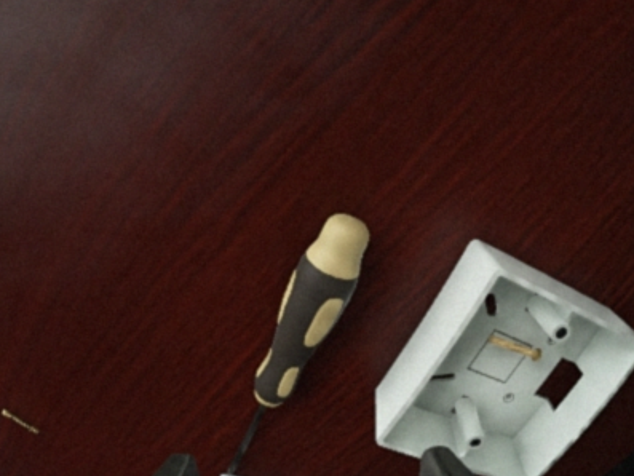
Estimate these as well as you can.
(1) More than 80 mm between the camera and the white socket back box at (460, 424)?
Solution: yes
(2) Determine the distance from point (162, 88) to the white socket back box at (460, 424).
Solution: 194 mm
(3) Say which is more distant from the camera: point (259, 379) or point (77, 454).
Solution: point (77, 454)
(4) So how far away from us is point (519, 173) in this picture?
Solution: 167 mm
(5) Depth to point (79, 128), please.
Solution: 172 mm
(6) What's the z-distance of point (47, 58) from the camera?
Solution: 162 mm
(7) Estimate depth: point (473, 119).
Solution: 161 mm
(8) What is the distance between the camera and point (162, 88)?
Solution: 165 mm
